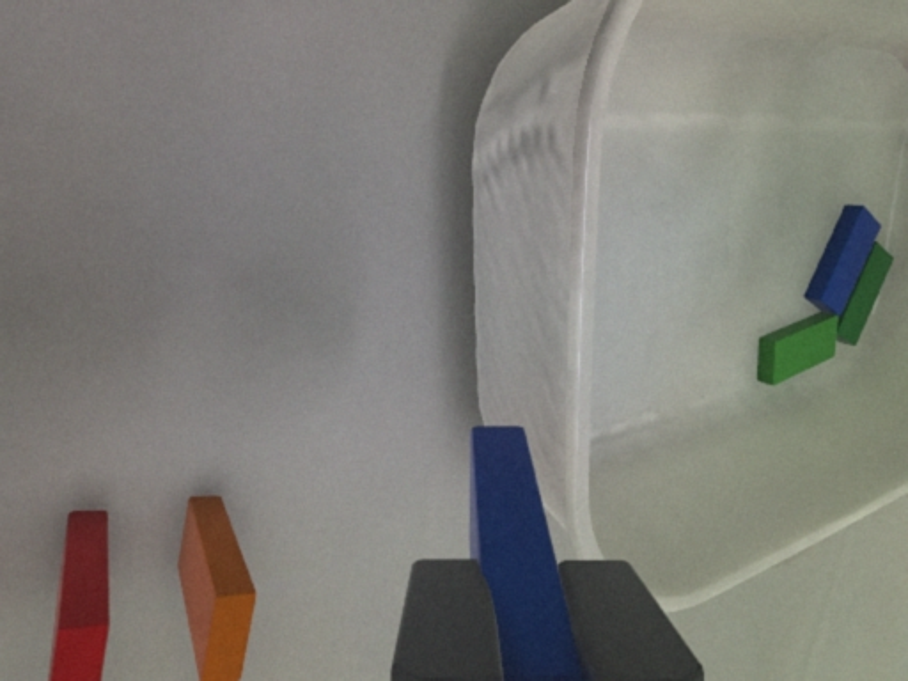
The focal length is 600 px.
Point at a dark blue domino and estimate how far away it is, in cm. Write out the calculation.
Position in the image: (848, 258)
Endpoints: (820, 309), (866, 207)
Size in pixels = sqrt((866 - 820)**2 + (309 - 207)**2) = 112 px
True size ~ 4.5 cm
Depth = focal length * true size / size in pixels = 600 * 4.5 / 112 = 24.1 cm
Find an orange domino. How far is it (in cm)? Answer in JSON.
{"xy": [217, 561], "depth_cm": 12.3}
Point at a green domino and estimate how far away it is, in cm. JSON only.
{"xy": [788, 352], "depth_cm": 24.2}
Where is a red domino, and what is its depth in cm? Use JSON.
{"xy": [78, 630], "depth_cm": 10.2}
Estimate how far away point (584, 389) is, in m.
0.12
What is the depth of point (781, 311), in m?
0.25
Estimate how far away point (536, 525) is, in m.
0.06
